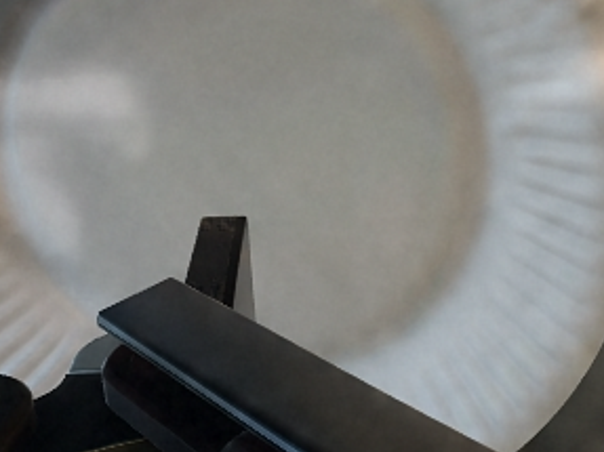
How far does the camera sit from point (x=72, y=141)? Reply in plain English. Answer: About 0.317 meters from the camera.
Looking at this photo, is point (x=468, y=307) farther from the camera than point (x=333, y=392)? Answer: yes
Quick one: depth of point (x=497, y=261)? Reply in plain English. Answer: 0.302 meters.
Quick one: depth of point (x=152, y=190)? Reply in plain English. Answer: 0.319 meters or so.
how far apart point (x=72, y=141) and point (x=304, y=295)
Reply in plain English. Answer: Close to 0.084 meters.
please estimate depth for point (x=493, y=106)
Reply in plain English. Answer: 0.287 meters, roughly.
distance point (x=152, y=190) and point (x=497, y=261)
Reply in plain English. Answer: That's roughly 0.104 meters.
